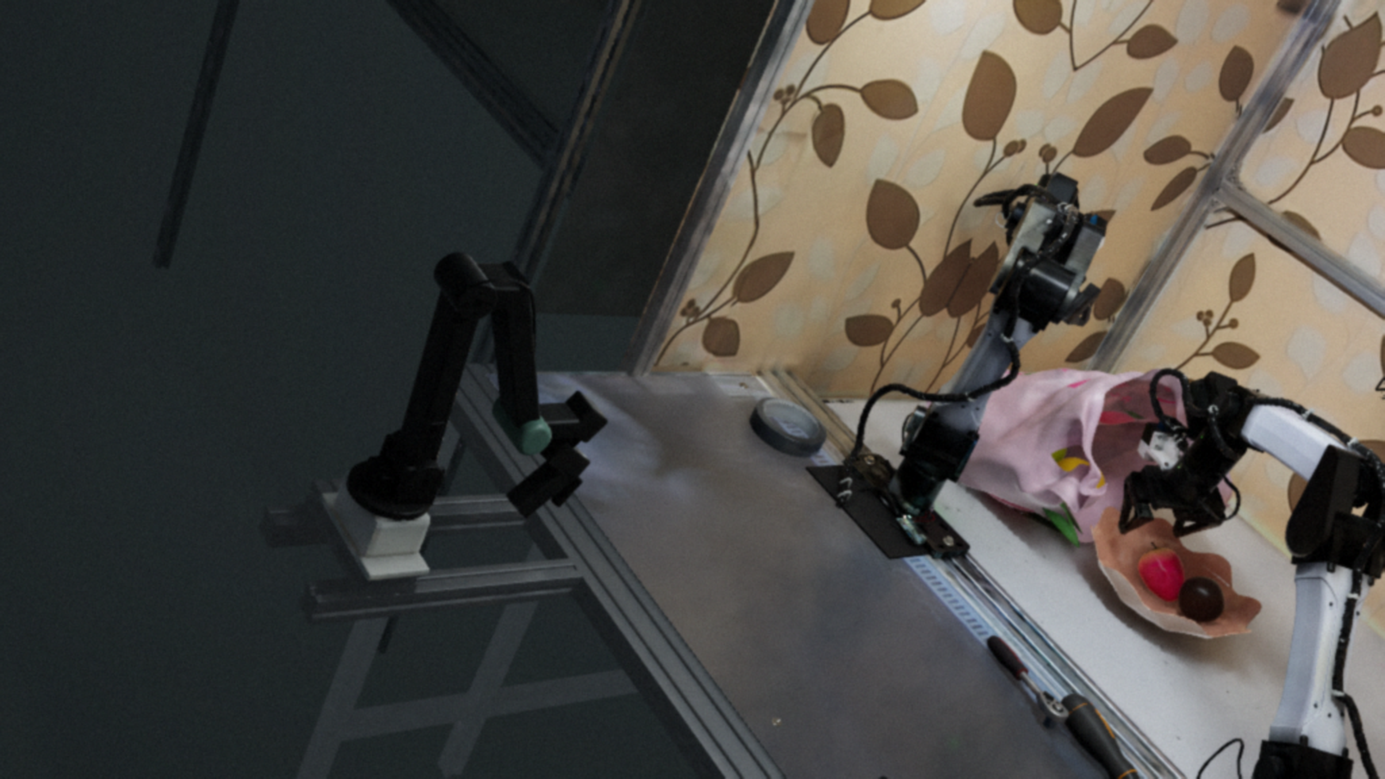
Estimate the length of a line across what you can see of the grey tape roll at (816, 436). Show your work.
Physical size ≈ 10.2 cm
Edges: (753, 410), (822, 444)
Size in the image = √((822 − 753)² + (444 − 410)²) = 77 px
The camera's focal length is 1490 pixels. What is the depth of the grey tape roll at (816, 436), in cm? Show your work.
Depth = focal length × physical size ÷ size in the image = 1490 × 10.2 ÷ 77 = 197.4 cm
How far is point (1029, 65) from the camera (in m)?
2.05
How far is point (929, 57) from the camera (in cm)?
193.7
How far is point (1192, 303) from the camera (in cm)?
250.5
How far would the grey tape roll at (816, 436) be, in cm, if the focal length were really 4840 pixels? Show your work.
Depth = focal length × physical size ÷ size in the image = 4840 × 10.2 ÷ 77 = 641.1 cm
